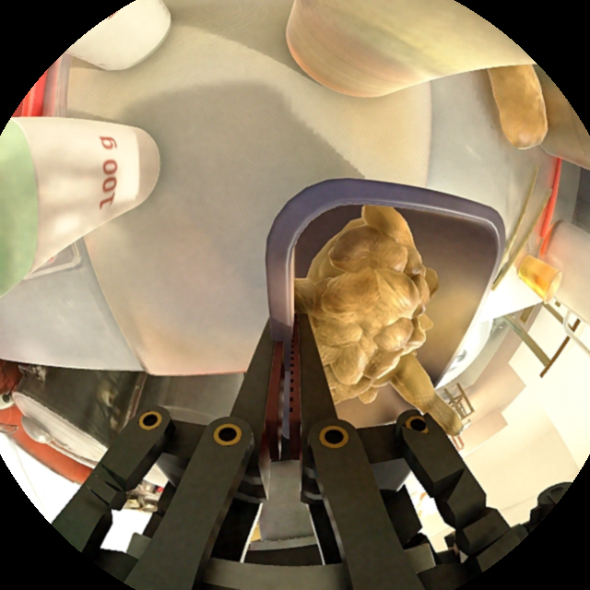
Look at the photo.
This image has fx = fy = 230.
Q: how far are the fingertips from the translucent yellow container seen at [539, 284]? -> Approximately 394 millimeters
